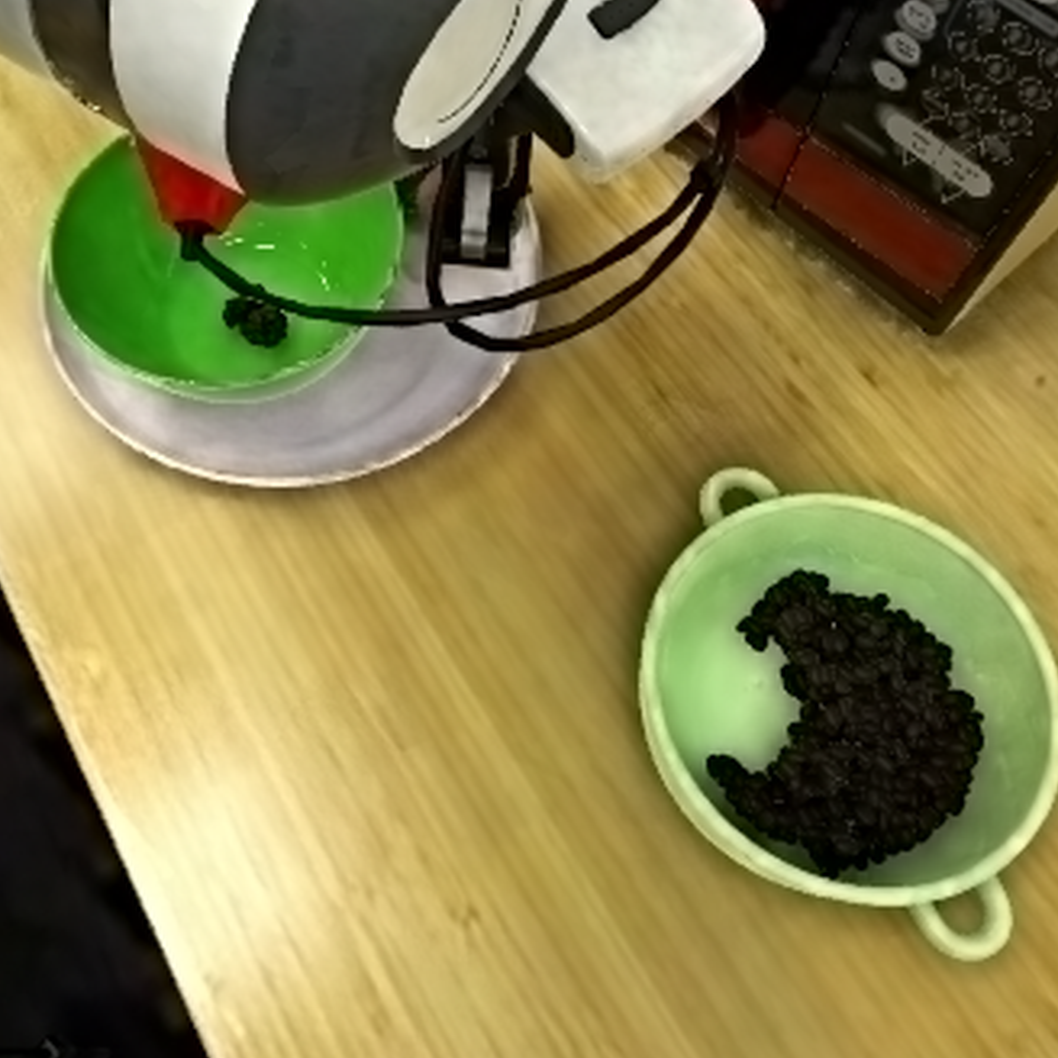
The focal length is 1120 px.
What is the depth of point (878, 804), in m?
0.438
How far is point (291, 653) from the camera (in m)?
0.482
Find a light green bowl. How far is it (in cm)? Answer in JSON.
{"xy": [724, 678], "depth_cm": 47.2}
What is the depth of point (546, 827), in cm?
44.8
